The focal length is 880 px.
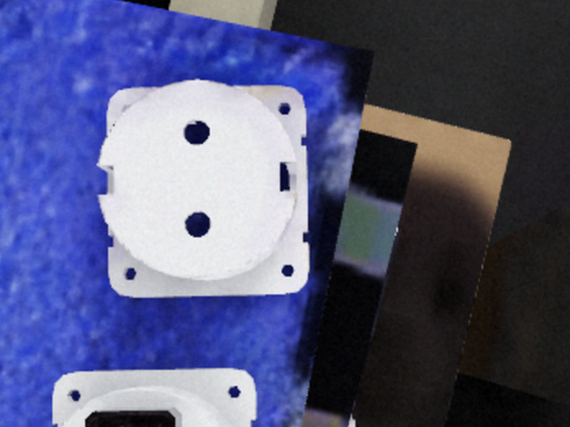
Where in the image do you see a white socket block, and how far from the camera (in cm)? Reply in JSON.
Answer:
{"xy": [244, 228], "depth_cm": 18.4}

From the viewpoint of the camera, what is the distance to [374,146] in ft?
0.837

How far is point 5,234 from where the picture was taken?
20.5 centimetres

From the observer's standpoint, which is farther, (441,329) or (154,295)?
(441,329)

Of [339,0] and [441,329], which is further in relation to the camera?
[339,0]

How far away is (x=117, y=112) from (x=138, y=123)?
19mm

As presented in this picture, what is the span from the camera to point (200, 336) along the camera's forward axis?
0.656 ft

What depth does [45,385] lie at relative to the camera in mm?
200

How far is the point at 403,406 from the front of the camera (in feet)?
2.630

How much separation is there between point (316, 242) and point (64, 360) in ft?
0.204

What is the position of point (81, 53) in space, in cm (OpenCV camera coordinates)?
(-4.6, -3.6, 21.0)

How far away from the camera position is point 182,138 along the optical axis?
187 mm

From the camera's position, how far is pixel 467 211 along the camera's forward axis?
823 millimetres

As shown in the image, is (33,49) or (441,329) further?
(441,329)

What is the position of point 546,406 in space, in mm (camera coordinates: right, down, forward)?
(360, 266, 1181)

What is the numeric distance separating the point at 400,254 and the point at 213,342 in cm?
63.4

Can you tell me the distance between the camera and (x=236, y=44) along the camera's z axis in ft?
0.684

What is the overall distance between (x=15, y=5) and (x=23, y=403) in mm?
91
